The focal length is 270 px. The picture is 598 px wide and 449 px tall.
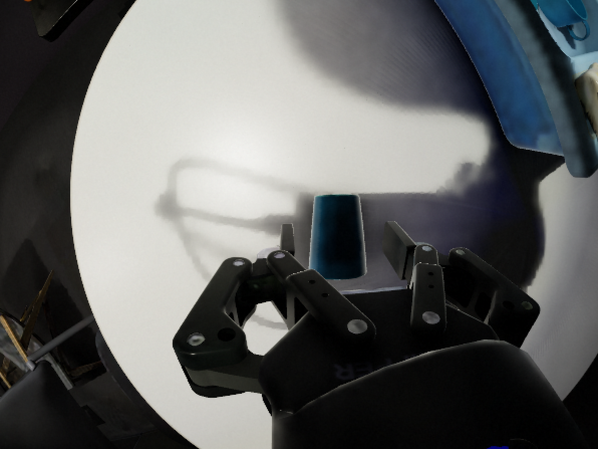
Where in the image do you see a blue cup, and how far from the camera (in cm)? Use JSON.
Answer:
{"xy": [347, 241], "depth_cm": 16.5}

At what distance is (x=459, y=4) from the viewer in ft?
0.47

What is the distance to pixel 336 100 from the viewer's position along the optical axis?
0.19 metres

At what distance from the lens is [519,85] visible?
137 mm

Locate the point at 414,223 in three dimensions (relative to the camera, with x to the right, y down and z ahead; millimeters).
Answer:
(92, -1, 202)

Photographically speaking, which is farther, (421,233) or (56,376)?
(56,376)

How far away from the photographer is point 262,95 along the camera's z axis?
18.6 centimetres

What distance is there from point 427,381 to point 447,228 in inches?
7.77

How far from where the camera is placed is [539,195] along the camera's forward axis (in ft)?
0.66

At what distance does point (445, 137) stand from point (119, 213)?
281 mm

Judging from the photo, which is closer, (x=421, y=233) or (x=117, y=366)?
(x=421, y=233)

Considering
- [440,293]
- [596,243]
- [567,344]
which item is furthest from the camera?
[567,344]

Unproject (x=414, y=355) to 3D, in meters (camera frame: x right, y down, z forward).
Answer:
(0.035, 0.039, 0.070)

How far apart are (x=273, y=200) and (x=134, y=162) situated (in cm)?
12.1

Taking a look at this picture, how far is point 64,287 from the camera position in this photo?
1.26 meters

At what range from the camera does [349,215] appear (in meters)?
0.17

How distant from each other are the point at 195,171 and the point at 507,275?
11.93 inches

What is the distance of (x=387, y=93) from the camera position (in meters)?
0.19
